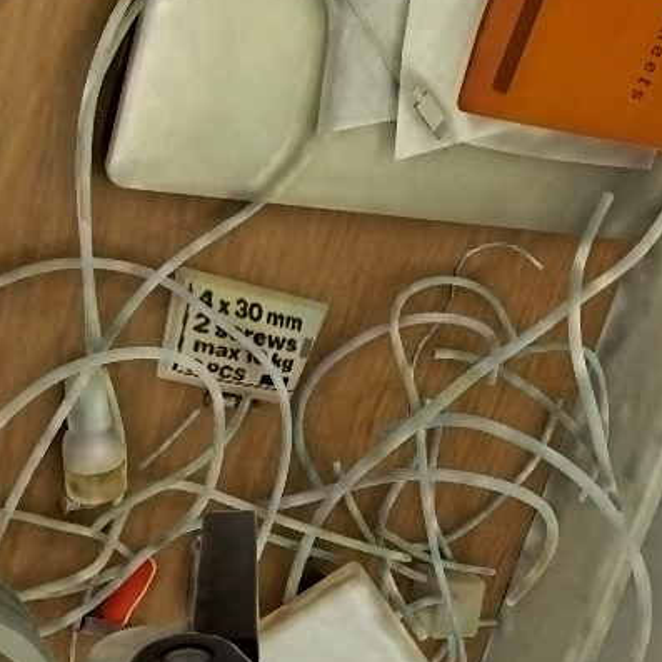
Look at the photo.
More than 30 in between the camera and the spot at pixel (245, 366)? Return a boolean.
false

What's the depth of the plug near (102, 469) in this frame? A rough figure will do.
17 in

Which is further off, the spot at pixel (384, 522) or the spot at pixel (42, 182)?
the spot at pixel (384, 522)

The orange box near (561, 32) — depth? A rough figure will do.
18 in

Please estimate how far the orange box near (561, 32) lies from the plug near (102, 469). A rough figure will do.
10 in

